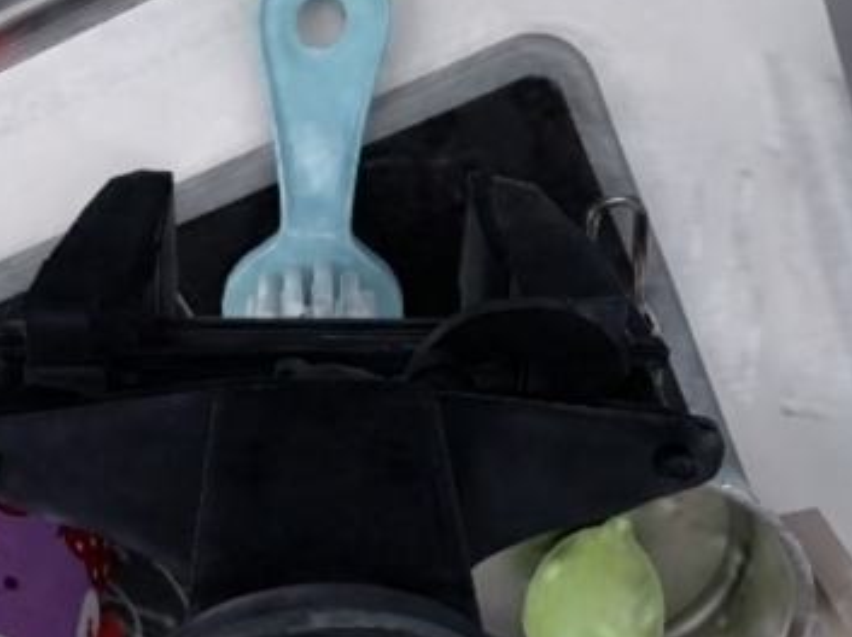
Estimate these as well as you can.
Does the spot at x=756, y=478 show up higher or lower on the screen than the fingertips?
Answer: lower
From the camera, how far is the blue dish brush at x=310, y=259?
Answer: roughly 220 mm
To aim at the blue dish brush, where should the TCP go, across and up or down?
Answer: 1 mm to the left, 20 mm down
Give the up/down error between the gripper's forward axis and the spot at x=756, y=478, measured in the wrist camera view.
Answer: 96 mm down
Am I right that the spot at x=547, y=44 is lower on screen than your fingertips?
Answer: no
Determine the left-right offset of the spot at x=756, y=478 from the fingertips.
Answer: 118 mm to the right
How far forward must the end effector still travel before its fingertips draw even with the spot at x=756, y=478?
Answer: roughly 42 mm
